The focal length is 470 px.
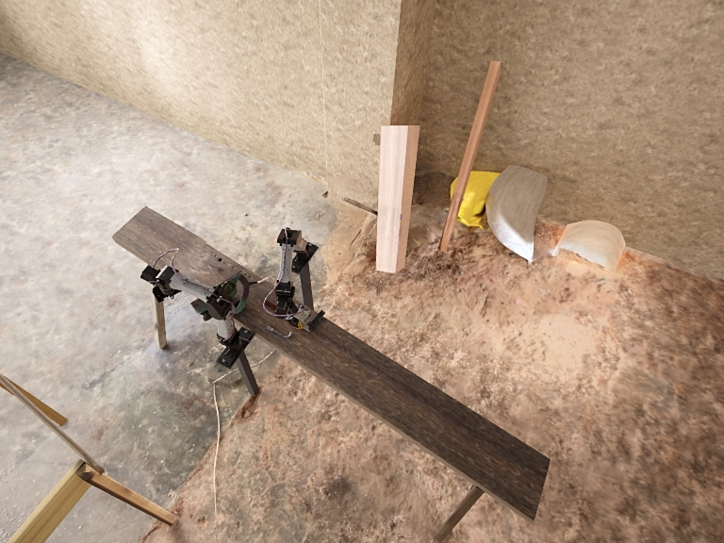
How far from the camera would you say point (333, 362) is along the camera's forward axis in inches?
87.65

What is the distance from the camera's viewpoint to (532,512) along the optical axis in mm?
1871

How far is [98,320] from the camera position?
304.8 cm

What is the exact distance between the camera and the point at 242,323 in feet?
7.675

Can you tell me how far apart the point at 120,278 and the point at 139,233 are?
30.41 inches

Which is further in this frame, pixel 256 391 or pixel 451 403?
pixel 256 391

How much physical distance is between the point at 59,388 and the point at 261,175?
6.837ft

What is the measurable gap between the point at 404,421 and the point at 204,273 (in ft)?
4.252

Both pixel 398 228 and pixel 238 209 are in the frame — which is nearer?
pixel 398 228

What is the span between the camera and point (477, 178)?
330.6cm

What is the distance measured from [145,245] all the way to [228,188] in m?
1.313

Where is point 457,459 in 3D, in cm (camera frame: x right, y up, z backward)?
(40.4, -79.5, -198.2)

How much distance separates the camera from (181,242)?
2626mm

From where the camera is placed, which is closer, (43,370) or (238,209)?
(43,370)

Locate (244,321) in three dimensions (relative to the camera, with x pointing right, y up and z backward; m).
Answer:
(-0.586, -0.252, -2.342)

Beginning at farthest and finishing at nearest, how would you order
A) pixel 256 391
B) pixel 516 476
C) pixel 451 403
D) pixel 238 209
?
1. pixel 238 209
2. pixel 256 391
3. pixel 451 403
4. pixel 516 476

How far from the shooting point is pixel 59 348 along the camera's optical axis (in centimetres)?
293.2

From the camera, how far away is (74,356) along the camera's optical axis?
2.895 metres

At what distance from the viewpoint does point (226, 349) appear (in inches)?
88.07

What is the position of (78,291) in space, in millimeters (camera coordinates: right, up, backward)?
(-1926, -138, -3189)

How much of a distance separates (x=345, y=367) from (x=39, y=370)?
1990mm

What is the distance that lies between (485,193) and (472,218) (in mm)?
189

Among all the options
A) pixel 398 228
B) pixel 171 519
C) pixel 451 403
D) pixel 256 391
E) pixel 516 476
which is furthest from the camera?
pixel 398 228
